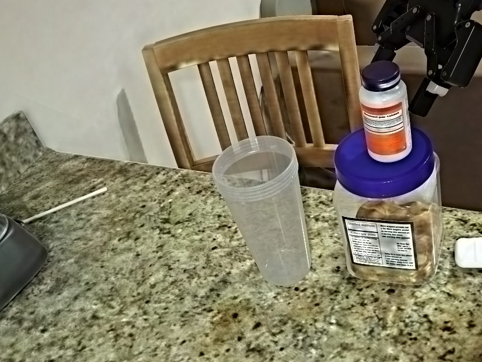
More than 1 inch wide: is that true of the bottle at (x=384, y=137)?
Yes.
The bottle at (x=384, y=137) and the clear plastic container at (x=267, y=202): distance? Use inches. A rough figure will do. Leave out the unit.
6
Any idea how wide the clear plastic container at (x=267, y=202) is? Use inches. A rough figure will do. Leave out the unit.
3
